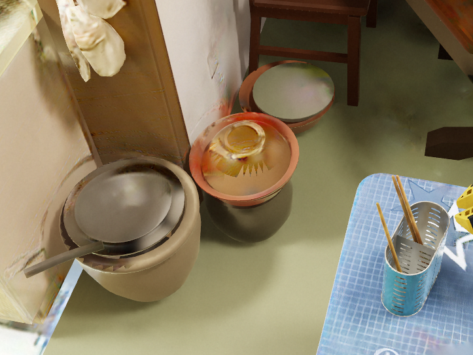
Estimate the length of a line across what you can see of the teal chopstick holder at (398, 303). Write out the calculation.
Physical size ≈ 20.6 cm
Edge pixels: (400, 317), (424, 201)
Apparent size = √((424 − 400)² + (317 − 201)²) = 118 px
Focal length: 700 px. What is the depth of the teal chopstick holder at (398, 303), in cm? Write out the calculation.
Distance = focal length × physical size ÷ apparent size = 700 × 20.6 ÷ 118 = 122.2 cm
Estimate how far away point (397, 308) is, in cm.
121.5
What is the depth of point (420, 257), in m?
1.21
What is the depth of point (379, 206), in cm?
109.9
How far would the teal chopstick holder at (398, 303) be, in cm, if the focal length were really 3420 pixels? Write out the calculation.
Distance = focal length × physical size ÷ apparent size = 3420 × 20.6 ÷ 118 = 597.1 cm
